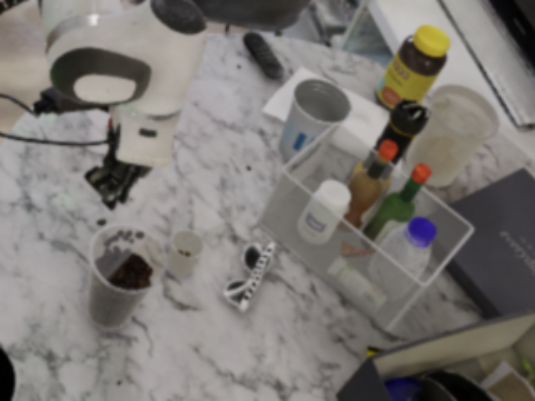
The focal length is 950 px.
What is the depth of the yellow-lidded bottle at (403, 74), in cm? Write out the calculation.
Actual size ≈ 8.1 cm
Endpoints: (388, 65), (429, 90)
Apparent size = √((429 - 388)² + (90 - 65)²) = 48 px
Distance from the camera = focal length × actual size / apparent size = 950 × 8.1 / 48 = 160.3 cm
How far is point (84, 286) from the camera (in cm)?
127.8
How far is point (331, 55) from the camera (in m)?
1.74
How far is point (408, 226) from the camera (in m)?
1.30
